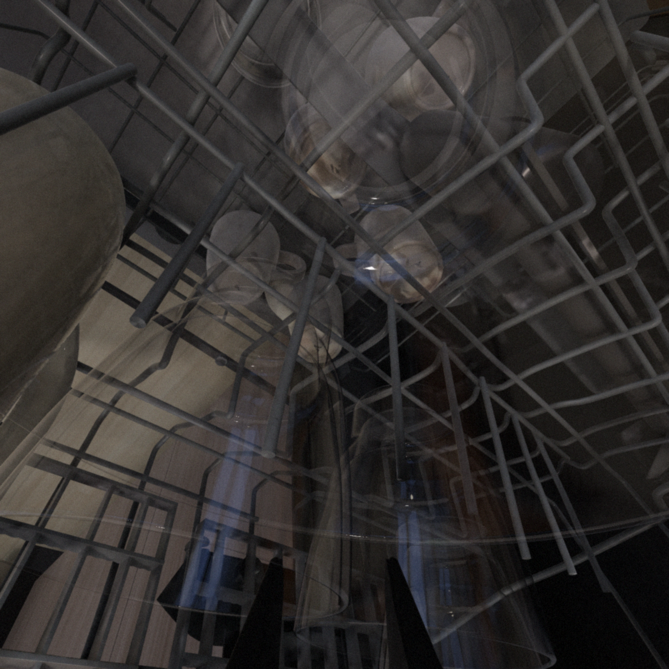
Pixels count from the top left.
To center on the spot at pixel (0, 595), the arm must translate left.
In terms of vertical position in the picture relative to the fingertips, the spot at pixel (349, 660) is further down.
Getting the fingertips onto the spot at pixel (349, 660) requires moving 1 centimeter to the right, 15 centimeters down and 8 centimeters forward.
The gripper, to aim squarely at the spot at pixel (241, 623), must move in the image down.
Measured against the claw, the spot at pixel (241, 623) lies left.
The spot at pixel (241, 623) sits 19 centimeters from the camera.
